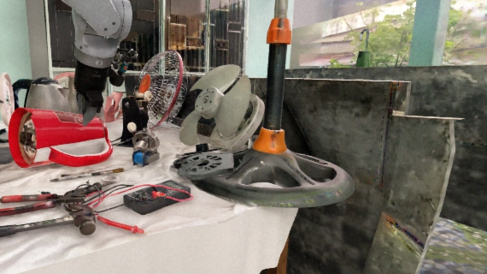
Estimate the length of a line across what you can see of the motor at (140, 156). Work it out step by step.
True size ≈ 6.9 cm
Endpoints: (133, 161), (152, 149)
Size in the image = √((152 − 133)² + (161 − 149)²) = 22 px
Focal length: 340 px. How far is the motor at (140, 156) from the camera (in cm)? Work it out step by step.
Depth = focal length × true size / size in the image = 340 × 6.9 / 22 = 106.6 cm
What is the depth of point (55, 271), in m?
0.49
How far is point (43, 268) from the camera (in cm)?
48.0
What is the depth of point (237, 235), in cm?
68.1
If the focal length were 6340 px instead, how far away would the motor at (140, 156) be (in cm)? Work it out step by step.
Depth = focal length × true size / size in the image = 6340 × 6.9 / 22 = 1988.5 cm
